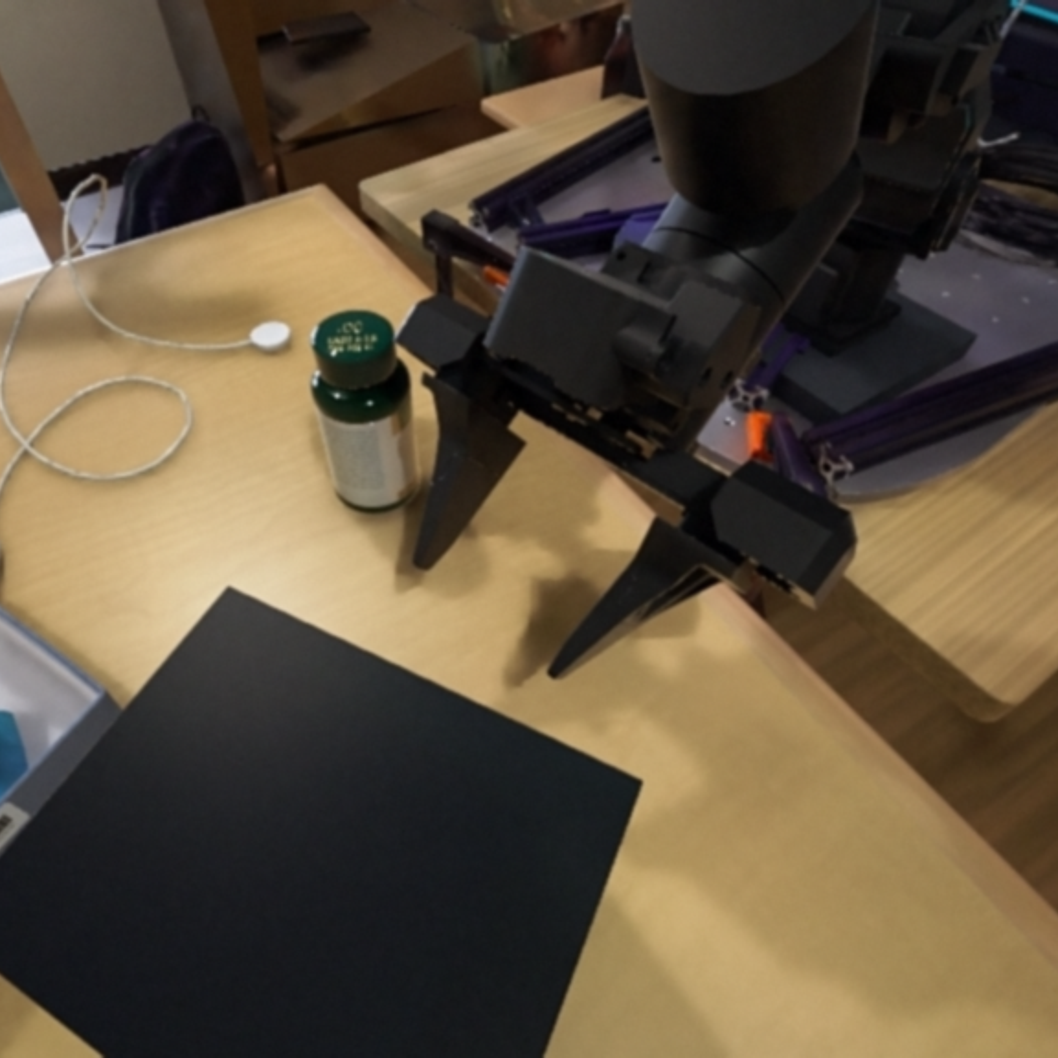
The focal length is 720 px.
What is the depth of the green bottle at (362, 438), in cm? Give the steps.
Physical size ≈ 4.7 cm
Edges: (325, 444), (415, 431)
Size in pixels = √((415 - 325)² + (444 - 431)²) = 91 px
Distance from the camera = focal length × physical size / size in pixels = 720 × 4.7 / 91 = 37.2 cm
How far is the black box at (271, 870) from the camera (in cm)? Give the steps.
Physical size ≈ 14.9 cm
Edges: (67, 775), (561, 1006)
Size in pixels = √((561 - 67)² + (1006 - 775)²) = 545 px
Distance from the camera = focal length × physical size / size in pixels = 720 × 14.9 / 545 = 19.7 cm
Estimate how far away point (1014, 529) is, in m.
0.43
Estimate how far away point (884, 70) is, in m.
0.21
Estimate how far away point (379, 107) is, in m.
1.79
